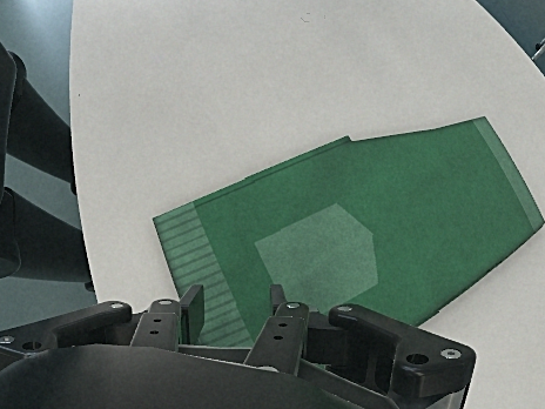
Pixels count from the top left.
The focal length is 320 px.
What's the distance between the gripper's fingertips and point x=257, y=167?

11.8 centimeters

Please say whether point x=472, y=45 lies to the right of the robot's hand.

yep

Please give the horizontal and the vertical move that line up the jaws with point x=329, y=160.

right: 6.6 centimeters; up: 8.4 centimeters

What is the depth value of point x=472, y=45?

32.3 centimeters

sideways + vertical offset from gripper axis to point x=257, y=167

right: 1.1 centimeters; up: 7.9 centimeters

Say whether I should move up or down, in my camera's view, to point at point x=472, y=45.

up

